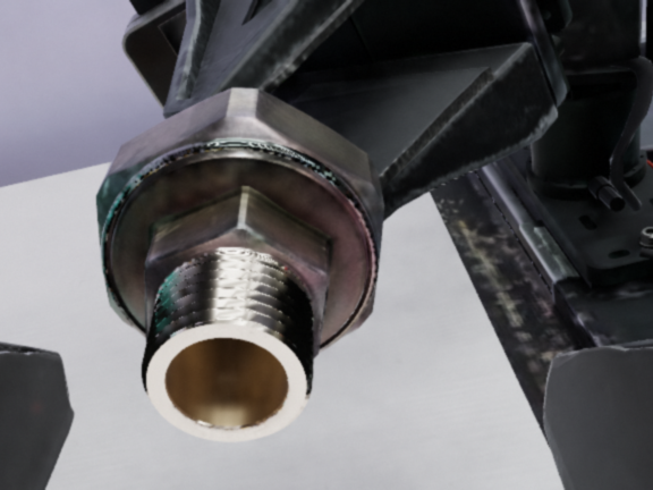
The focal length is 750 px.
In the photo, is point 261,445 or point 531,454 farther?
point 261,445

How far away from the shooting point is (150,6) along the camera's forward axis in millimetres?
259

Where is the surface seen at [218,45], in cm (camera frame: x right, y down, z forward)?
(-2.0, -3.7, 13.9)

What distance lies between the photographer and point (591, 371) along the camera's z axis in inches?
3.78

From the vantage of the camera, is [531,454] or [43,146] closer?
[531,454]

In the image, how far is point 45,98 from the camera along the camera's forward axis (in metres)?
0.727

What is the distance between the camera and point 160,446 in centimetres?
36.8

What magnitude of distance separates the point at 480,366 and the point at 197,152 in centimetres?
30.0

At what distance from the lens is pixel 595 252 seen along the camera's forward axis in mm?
394

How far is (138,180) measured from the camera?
0.318ft

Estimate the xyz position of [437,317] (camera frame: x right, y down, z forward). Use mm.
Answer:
(61, 39, 412)

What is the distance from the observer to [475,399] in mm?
353

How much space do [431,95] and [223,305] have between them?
89 mm

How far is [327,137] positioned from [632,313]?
31.5 centimetres

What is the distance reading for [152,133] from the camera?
0.105 metres

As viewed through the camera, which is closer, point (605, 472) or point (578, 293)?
point (605, 472)

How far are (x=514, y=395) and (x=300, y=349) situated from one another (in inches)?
11.30
